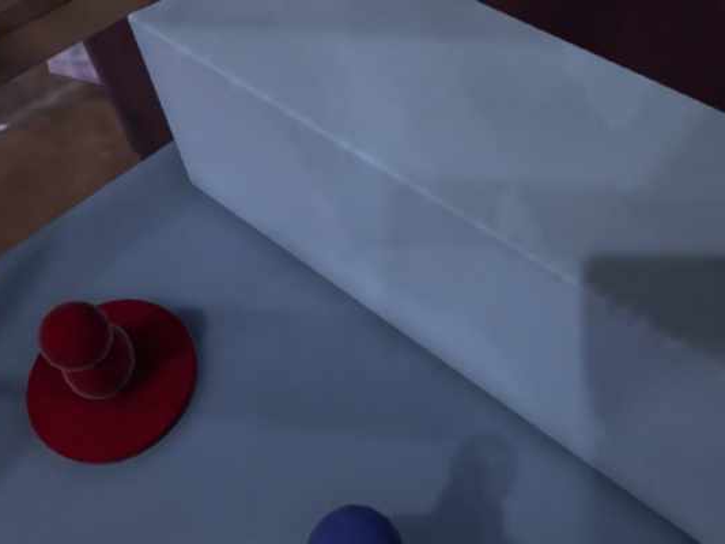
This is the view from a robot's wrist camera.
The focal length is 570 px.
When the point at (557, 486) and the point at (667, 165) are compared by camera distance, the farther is the point at (557, 486).
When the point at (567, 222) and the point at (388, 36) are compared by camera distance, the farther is the point at (388, 36).
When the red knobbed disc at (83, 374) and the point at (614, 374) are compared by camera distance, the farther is the red knobbed disc at (83, 374).
